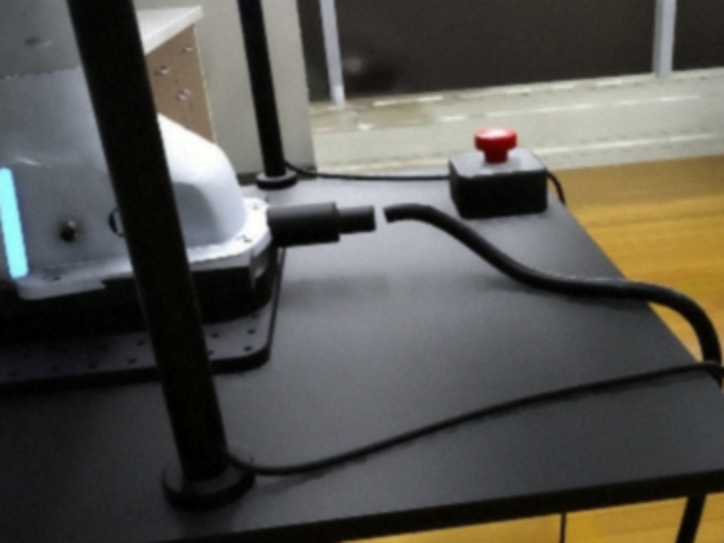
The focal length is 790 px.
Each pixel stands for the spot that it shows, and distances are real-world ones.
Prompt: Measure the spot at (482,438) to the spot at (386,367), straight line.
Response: Around 10.4 centimeters.

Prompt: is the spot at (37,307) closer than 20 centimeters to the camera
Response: No.

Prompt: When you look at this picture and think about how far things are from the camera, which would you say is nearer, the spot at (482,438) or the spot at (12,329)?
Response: The spot at (482,438).

